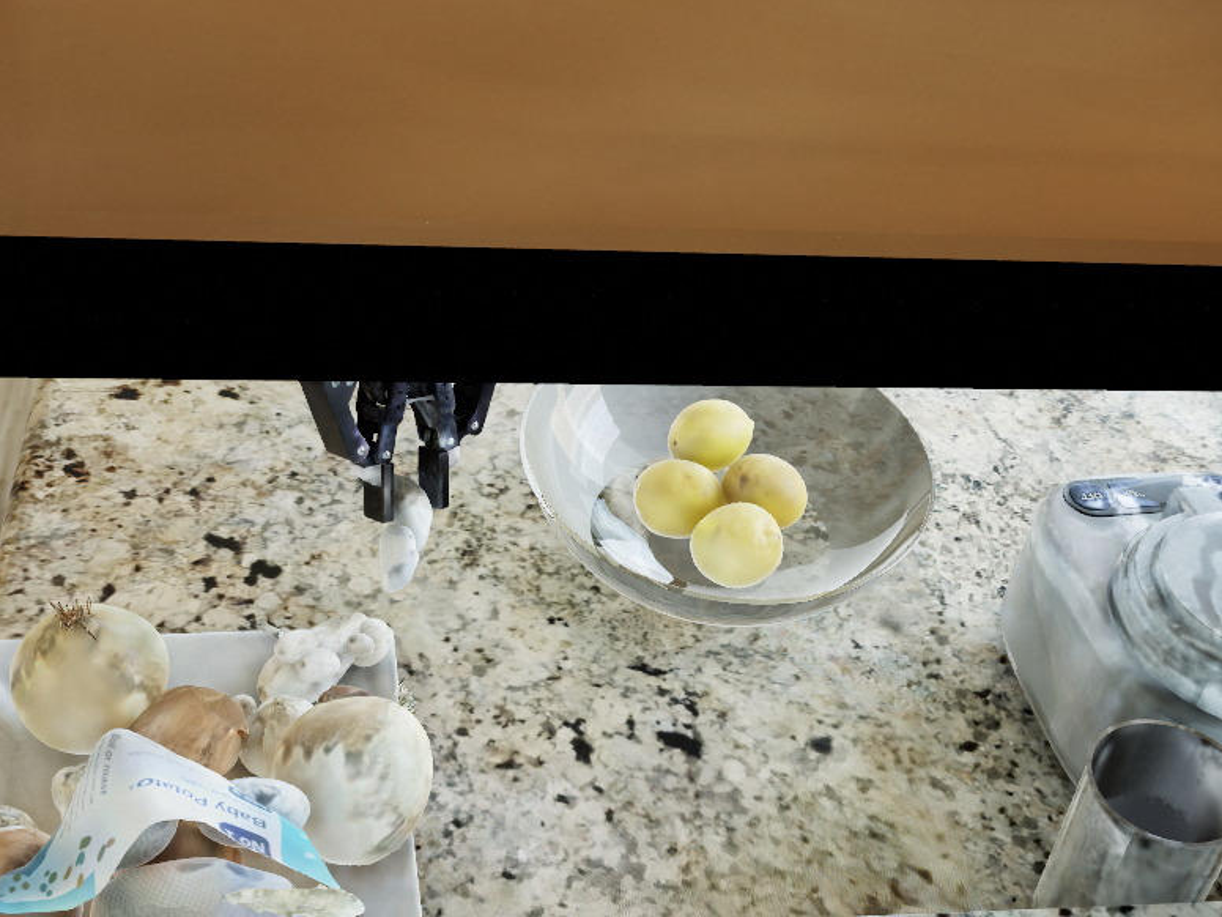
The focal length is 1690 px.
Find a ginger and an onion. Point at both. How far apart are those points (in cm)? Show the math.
Ginger: pixel (410, 539), depth ~ 101.7 cm
Onion: pixel (334, 755), depth ~ 94.0 cm
Difference across the image ~ 11.9 cm
Depth difference = 101.7 - 94.0 = 7.7 cm
Total distance = sqrt(difference across the image**2 + depth difference**2) = sqrt(11.9**2 + 7.7**2) = 14.2 cm
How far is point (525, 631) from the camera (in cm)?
117.1
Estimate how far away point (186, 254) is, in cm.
56.5
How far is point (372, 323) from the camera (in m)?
0.592
